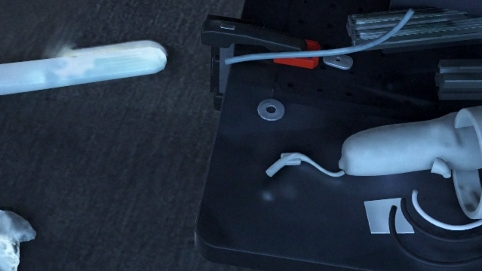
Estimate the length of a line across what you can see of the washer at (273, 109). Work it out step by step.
Real size ≈ 2.2 cm
Edge pixels: (257, 109), (284, 109)
Size in the image = 284 − 257 = 27 px
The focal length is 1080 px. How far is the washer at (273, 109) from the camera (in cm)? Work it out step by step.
Depth = focal length × real size / size in the image = 1080 × 2.2 / 27 = 88.0 cm
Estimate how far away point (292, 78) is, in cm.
92.6
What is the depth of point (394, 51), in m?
0.952
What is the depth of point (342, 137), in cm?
90.7
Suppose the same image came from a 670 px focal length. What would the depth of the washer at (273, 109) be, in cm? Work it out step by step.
Depth = focal length × real size / size in the image = 670 × 2.2 / 27 = 54.6 cm
